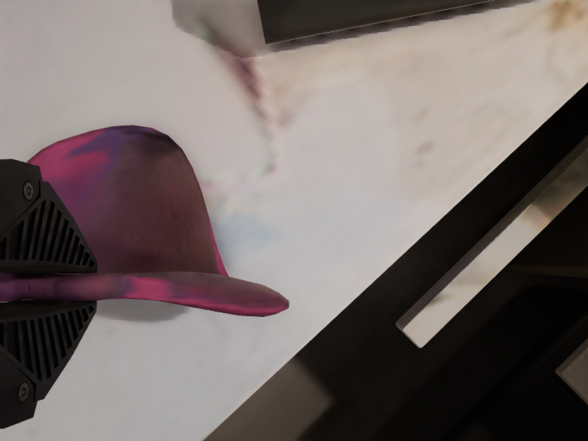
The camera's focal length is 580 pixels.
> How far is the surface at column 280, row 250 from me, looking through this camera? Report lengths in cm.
28.8 cm
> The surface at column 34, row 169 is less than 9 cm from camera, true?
no
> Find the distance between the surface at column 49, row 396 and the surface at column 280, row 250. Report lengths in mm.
135 mm
